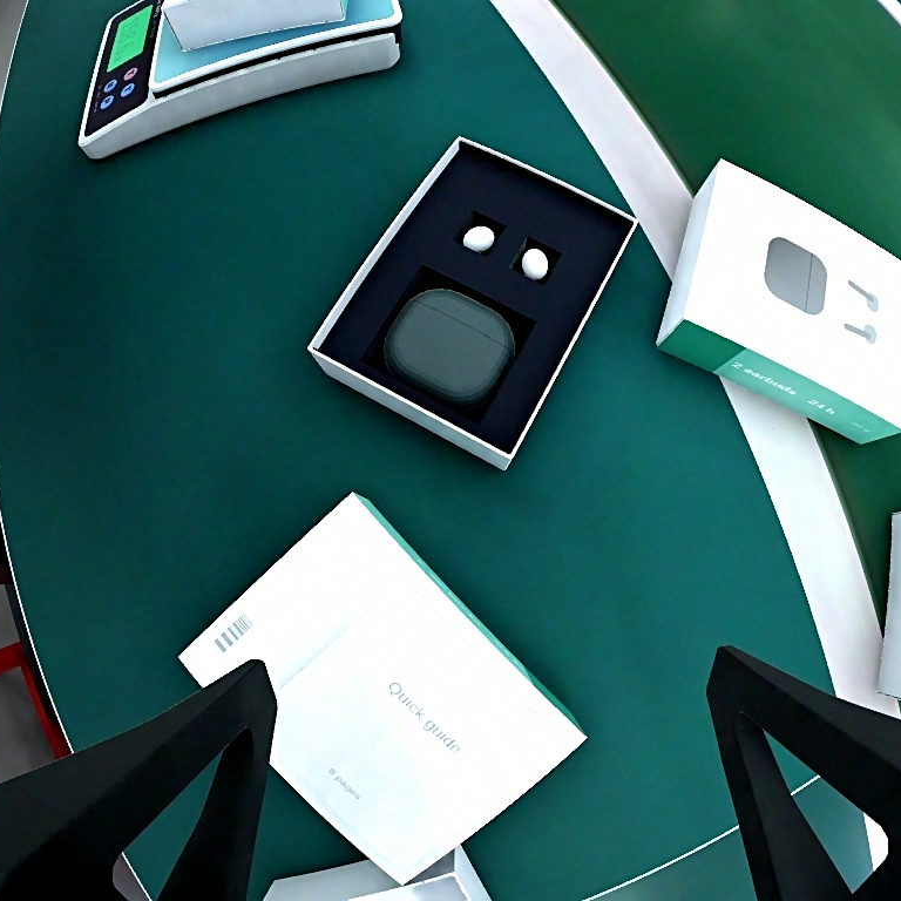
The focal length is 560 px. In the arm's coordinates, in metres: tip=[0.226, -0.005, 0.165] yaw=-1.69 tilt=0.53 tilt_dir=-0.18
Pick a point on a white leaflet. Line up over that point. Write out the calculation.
White leaflet: at (399, 758)
Going straight down, the gripper lands at: (476, 612)
Gap right in the image ≈ -0.031 m
Gap up in the image ≈ -0.050 m
Image right, in the arm's axes = (cos(yaw), sin(yaw)) = (cos(-1.69), sin(-1.69)) = (-0.119, -0.993)
Image up, in the arm's axes = (-sin(yaw), cos(yaw)) = (0.993, -0.119)
Move = gap right × image right + gap up × image up = -0.031 × (-0.119, -0.993) + (-0.050) × (0.993, -0.119) = (-0.046, 0.037) m
Goal = tip + move = (0.226, -0.005) + (-0.046, 0.037) = (0.180, 0.032) m
Length of the move = √((-0.046)² + 0.037²) = 0.059 m
Already lined up (within 0.02 m)? 0.059 ≥ 0.02, so no
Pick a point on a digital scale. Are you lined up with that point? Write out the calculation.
Digital scale: at (139, 42)
Going straight down, the gripper lands at: (476, 612)
Gap right in the image ≈ -0.216 m
Gap up in the image ≈ 0.339 m
Image right, in the arm's axes = (cos(yaw), sin(yaw)) = (cos(-1.69), sin(-1.69)) = (-0.119, -0.993)
Image up, in the arm's axes = (-sin(yaw), cos(yaw)) = (0.993, -0.119)
Move = gap right × image right + gap up × image up = -0.216 × (-0.119, -0.993) + 0.339 × (0.993, -0.119) = (0.362, 0.174) m
Goal = tip + move = (0.226, -0.005) + (0.362, 0.174) = (0.588, 0.169) m
Length of the move = √(0.362² + 0.174²) = 0.402 m
Lined up (within 0.02 m)? 0.402 ≥ 0.02, so no
